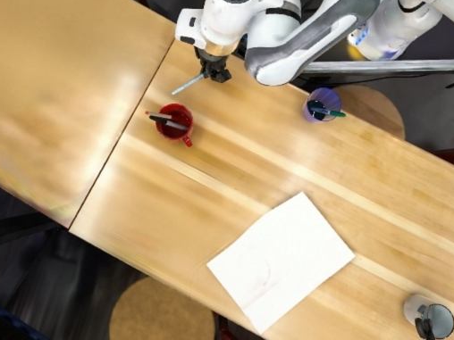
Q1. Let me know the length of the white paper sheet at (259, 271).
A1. 29.5 cm

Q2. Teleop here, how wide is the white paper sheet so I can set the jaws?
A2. 20.9 cm

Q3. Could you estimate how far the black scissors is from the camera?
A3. 84.2 cm

